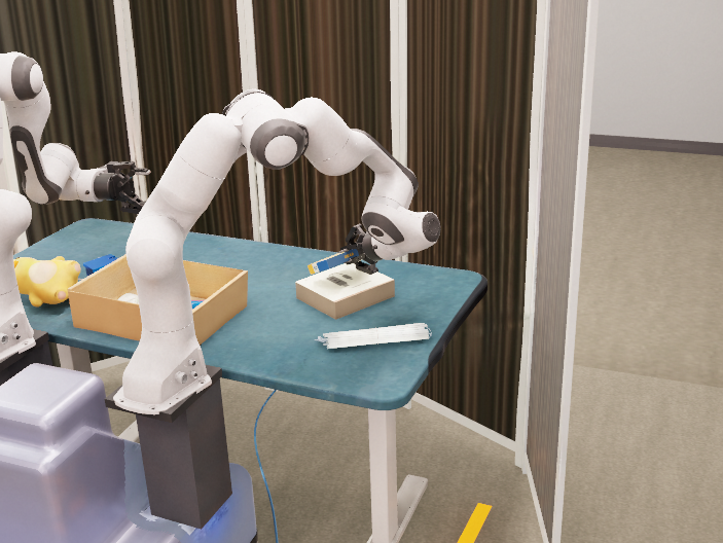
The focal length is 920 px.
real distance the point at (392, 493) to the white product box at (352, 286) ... 2.0 ft
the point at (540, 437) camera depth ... 8.6 ft
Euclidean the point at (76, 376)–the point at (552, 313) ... 3.9 ft
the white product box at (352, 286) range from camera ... 7.8 ft
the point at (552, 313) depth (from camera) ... 7.8 ft
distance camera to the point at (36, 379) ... 6.7 ft
